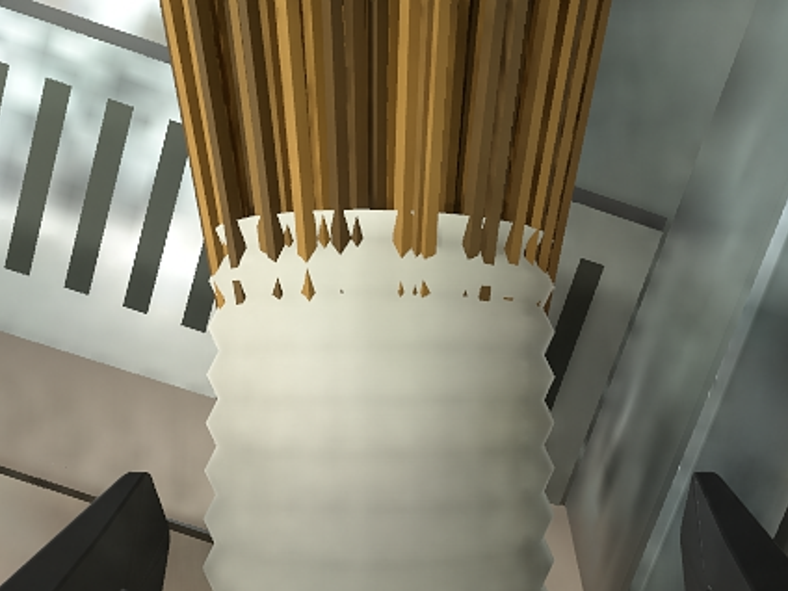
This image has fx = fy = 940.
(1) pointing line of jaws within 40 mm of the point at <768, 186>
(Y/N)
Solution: N
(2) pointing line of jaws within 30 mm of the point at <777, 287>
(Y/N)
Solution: N
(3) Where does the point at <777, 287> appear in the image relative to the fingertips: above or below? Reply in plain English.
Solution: The point at <777, 287> appears above the fingertips in the image.
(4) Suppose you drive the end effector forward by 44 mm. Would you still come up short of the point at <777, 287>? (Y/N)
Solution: N
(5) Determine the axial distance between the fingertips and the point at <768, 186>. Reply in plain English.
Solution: 37 mm forward.
